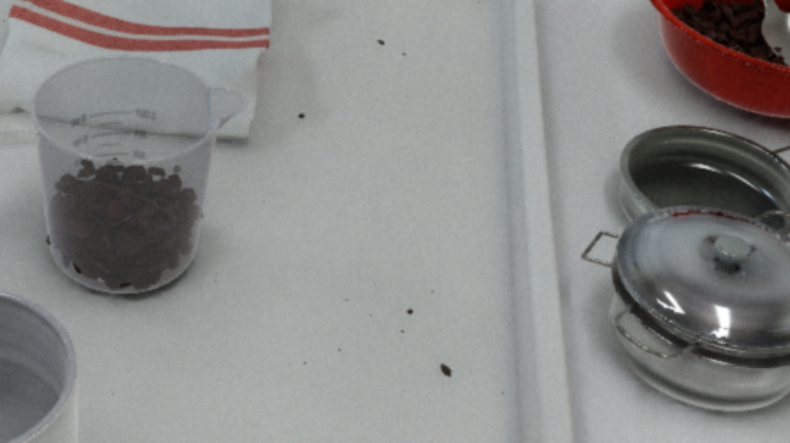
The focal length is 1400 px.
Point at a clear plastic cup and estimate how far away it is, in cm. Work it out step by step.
Pixel: (174, 114)
Edges: (57, 263), (117, 54)
Size in pixels = √((117 − 57)² + (263 − 54)²) = 217 px
True size ≈ 9.9 cm
Depth = focal length × true size ÷ size in pixels = 1400 × 9.9 ÷ 217 = 63.9 cm
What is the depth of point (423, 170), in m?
0.733
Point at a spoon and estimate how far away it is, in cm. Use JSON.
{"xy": [776, 30], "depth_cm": 84.0}
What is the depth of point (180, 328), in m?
0.623
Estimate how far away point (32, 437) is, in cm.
44.3
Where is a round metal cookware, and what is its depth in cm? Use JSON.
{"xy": [677, 332], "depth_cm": 60.2}
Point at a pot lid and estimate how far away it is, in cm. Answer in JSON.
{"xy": [747, 272], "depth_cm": 61.1}
